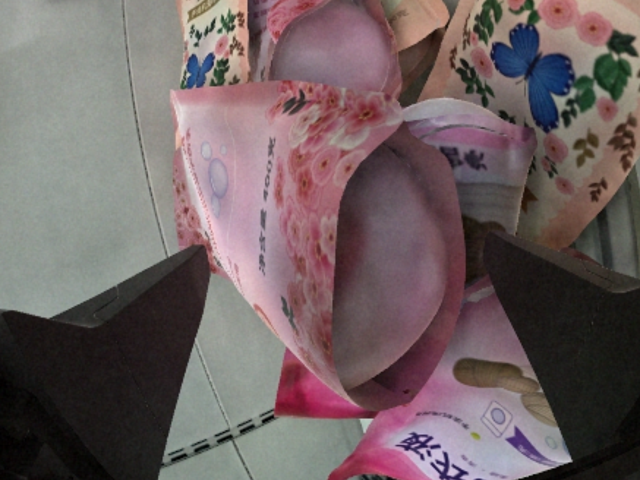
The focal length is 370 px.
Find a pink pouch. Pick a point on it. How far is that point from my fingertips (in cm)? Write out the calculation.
Where the fingertips would meet: pixel (349, 255), depth ≈ 11.1 cm
Pink pouch: pixel (341, 221), depth ≈ 9.0 cm
Forward = object depth − fingertip depth = 9.0 − 11.1 = -2.1 cm
Right of the fingertips ≈ -0.3 cm
Down from the fingertips ≈ -1.0 cm
Straight-line distance = √(forward² + right² + down²) = √((-2.1)² + (-0.3)² + (-1.0)²) = 2.3 cm
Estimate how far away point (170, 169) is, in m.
0.31
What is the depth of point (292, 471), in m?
0.34
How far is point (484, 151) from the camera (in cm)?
11.5
